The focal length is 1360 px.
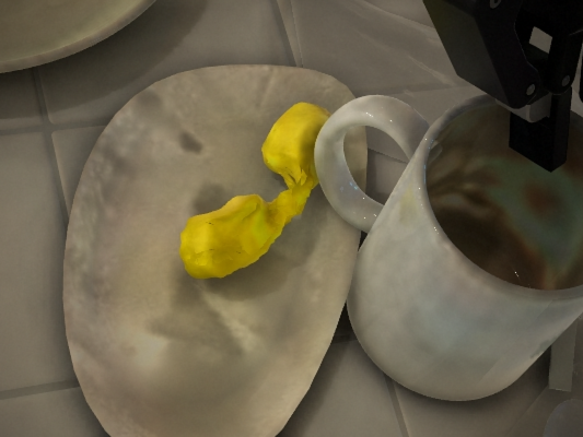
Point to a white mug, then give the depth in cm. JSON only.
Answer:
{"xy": [511, 234], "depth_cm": 56.0}

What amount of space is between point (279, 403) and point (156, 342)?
0.175 feet

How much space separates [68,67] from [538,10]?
0.714 ft

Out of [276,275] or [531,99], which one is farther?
[276,275]

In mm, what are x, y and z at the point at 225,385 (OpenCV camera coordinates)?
(-25, 64, 519)

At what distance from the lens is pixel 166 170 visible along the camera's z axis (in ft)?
1.825

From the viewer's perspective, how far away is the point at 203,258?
1.680 feet

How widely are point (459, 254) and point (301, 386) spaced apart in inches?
3.67

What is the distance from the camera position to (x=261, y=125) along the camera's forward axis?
57.6cm

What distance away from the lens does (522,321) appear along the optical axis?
1.541 feet

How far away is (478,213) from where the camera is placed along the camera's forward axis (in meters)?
0.561

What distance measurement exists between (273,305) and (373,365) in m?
0.046

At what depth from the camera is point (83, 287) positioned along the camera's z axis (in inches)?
20.37

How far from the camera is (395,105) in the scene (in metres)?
0.492

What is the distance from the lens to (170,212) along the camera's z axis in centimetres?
54.8

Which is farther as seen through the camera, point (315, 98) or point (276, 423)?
point (315, 98)

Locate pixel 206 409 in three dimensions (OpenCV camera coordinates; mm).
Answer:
(-32, 72, 511)
